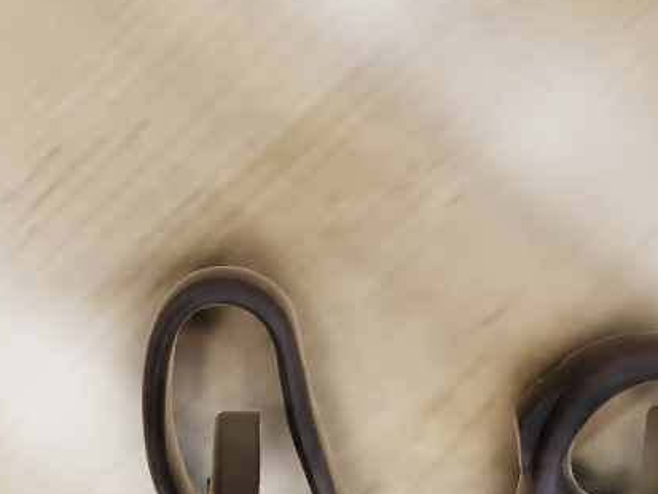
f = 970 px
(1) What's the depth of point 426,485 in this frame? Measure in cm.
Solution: 17.3 centimeters
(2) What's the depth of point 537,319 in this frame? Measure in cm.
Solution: 16.7 centimeters
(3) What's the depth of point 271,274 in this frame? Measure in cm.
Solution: 16.2 centimeters
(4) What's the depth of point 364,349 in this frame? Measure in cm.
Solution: 16.6 centimeters
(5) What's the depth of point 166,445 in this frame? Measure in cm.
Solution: 15.5 centimeters
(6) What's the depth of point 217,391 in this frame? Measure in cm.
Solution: 16.6 centimeters
